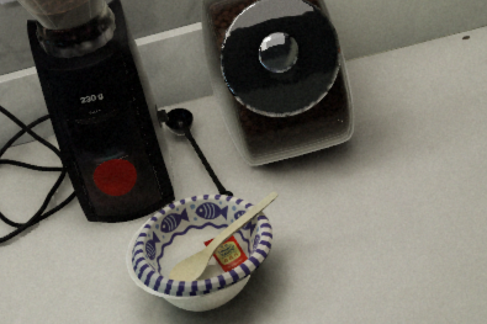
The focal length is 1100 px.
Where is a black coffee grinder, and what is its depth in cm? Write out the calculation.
Location: (67, 53)
Opposite edges: (46, 106), (145, 70)
Apparent size = √((145 − 46)² + (106 − 70)²) = 105 px
Physical size ≈ 12.1 cm
Distance from the camera = focal length × physical size ÷ apparent size = 1100 × 12.1 ÷ 105 = 126.8 cm
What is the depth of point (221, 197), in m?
1.199
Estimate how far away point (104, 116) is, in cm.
122.0
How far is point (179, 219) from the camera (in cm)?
121.2
